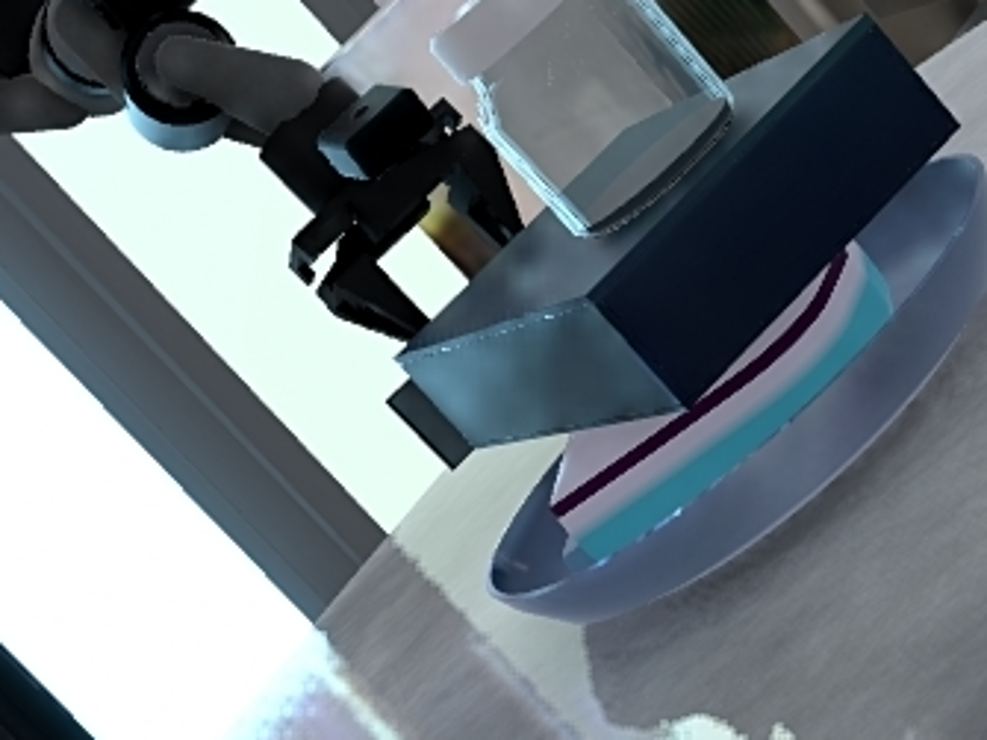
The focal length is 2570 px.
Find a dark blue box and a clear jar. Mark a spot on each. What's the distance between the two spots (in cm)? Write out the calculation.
Dark blue box: pixel (596, 340), depth ≈ 91.7 cm
Clear jar: pixel (567, 125), depth ≈ 92.6 cm
Gap in the image plane ≈ 7.9 cm
Depth gap = 92.6 - 91.7 = 0.9 cm
Distance = sqrt(gap in the image plane^2 + depth gap^2) = sqrt(7.9^2 + 0.9^2) = 8.0 cm
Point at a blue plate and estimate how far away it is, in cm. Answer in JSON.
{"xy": [944, 266], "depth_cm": 89.8}
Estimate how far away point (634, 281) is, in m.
0.898
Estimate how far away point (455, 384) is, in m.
1.082
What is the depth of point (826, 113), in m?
0.924
